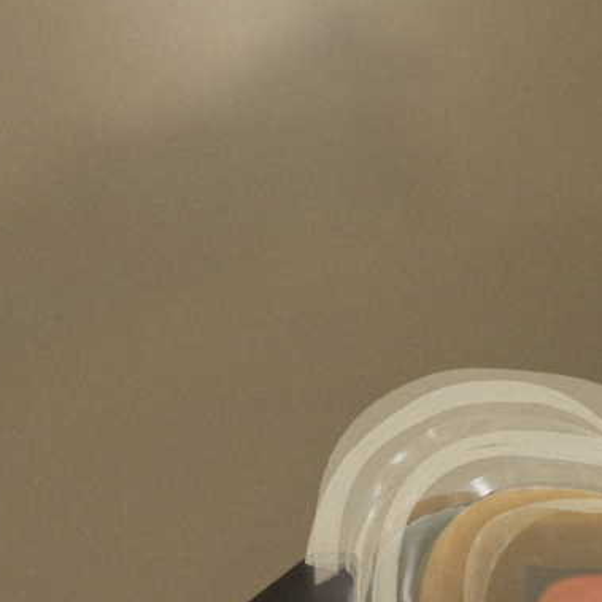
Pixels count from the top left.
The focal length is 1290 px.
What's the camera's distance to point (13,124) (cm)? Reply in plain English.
In camera coordinates, point (13,124) has a depth of 36.1 cm.

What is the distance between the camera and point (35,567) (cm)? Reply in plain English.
The estimated depth of point (35,567) from the camera is 29.4 cm.

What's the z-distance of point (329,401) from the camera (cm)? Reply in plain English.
The camera sees point (329,401) at a depth of 31.6 cm.

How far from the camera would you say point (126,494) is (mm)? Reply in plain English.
Point (126,494) sits 303 mm from the camera.

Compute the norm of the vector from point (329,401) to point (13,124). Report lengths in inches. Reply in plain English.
distance from point (329,401) to point (13,124) is roughly 4.8 in

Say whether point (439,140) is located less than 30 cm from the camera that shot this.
no

